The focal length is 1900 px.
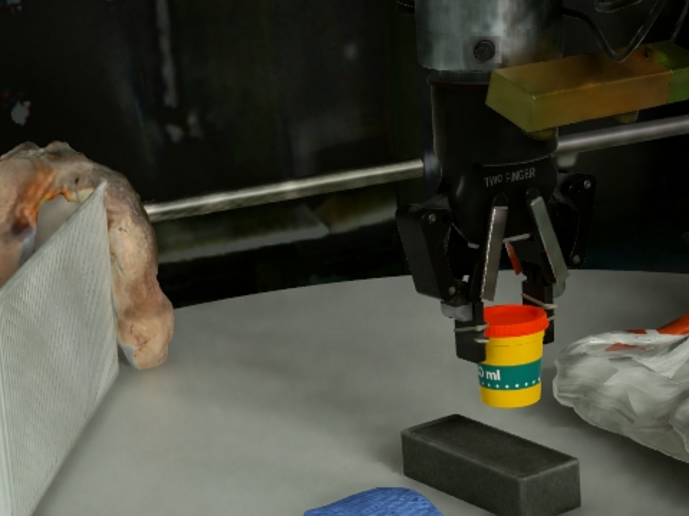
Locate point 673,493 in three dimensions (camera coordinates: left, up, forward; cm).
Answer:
(-20.6, -14.7, 118.0)

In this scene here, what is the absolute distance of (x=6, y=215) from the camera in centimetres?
145.6

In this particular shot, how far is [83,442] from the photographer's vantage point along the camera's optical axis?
4.450 feet

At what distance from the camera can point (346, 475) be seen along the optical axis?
49.37 inches

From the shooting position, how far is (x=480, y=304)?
114.5 cm

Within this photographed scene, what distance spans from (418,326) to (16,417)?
1.567 feet

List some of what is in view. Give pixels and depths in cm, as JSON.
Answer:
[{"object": "dark rectangular block", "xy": [477, 460], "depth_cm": 117.2}, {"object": "small tub", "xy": [497, 377], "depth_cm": 116.1}]

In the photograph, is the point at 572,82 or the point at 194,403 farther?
the point at 194,403

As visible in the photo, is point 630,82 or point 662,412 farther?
point 662,412

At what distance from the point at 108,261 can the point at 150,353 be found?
90 mm

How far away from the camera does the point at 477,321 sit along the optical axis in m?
1.146

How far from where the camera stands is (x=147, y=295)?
1.496m

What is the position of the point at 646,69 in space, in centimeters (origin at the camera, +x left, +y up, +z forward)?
(-17.2, 10.7, 107.7)

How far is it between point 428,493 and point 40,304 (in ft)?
0.929

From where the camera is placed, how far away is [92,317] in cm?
140.8

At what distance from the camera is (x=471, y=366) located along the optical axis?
4.796 feet

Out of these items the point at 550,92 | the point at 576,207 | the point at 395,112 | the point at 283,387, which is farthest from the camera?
the point at 395,112

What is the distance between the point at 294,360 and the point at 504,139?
44.9cm
